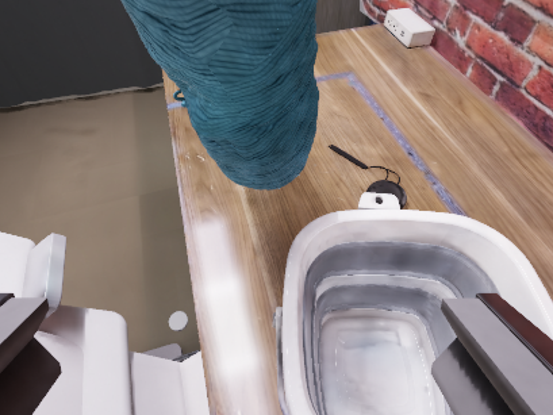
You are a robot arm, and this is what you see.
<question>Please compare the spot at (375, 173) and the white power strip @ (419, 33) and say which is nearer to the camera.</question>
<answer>the spot at (375, 173)</answer>
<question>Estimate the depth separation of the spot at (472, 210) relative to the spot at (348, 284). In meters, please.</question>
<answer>about 0.166 m</answer>
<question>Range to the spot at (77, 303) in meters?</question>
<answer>about 1.431 m</answer>
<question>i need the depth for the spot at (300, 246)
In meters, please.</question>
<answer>about 0.361 m</answer>
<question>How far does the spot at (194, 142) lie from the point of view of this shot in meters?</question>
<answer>about 0.734 m</answer>
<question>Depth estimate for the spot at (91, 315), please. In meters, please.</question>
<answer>about 0.688 m</answer>
